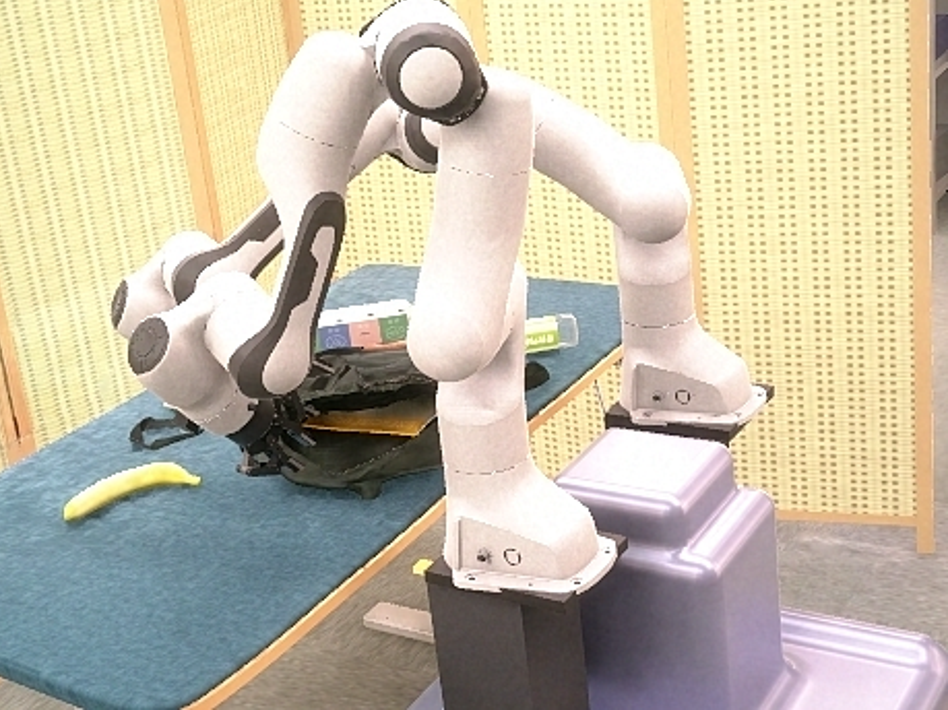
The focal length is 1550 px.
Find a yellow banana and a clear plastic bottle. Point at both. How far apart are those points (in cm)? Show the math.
Yellow banana: pixel (116, 492), depth ≈ 228.8 cm
Clear plastic bottle: pixel (544, 341), depth ≈ 262.2 cm
Gap across the image ≈ 69.3 cm
Depth gap = 262.2 - 228.8 = 33.4 cm
Straight-line distance = sqrt(gap across the image^2 + depth gap^2) = sqrt(69.3^2 + 33.4^2) = 76.9 cm
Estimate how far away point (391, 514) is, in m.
2.15
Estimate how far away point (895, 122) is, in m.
2.97
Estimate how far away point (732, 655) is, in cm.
208.5
